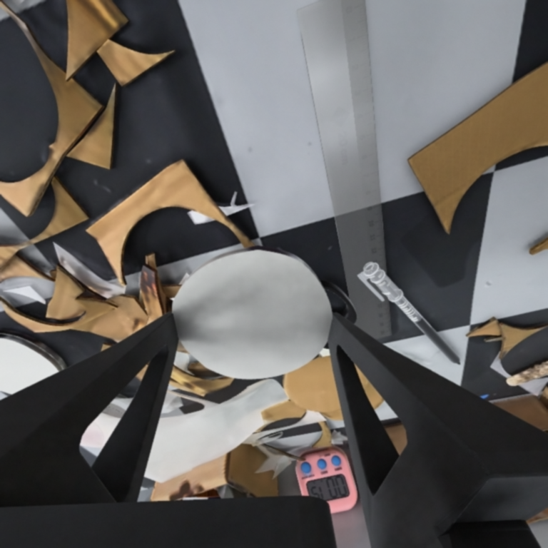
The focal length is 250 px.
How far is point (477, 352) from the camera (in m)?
0.23
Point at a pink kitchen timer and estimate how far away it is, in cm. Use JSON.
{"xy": [330, 469], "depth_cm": 29.7}
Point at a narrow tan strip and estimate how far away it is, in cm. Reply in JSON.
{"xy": [532, 372], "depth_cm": 23.6}
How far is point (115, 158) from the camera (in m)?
0.14
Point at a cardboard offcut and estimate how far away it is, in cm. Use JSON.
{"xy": [163, 190], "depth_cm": 14.0}
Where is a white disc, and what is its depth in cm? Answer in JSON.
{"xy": [262, 306], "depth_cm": 10.8}
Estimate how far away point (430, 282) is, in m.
0.19
